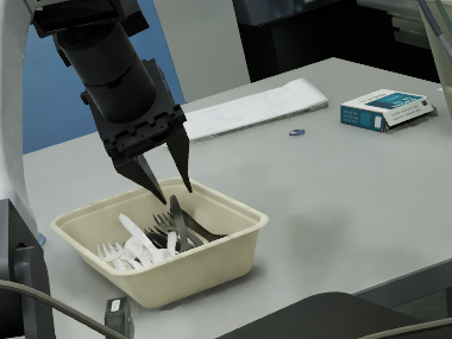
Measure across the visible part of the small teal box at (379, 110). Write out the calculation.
Actual size ≈ 9.6 cm
Endpoints: (341, 104), (420, 118)
Size in the image = √((420 - 341)² + (118 - 104)²) = 80 px
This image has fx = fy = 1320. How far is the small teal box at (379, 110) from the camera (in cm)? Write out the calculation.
Distance from the camera = focal length · actual size / size in the image = 1320 · 9.6 / 80 = 158.4 cm
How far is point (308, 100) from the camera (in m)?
1.664
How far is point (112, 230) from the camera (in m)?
1.323
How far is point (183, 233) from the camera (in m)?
1.247
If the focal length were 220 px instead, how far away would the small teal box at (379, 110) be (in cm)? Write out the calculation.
Distance from the camera = focal length · actual size / size in the image = 220 · 9.6 / 80 = 26.4 cm
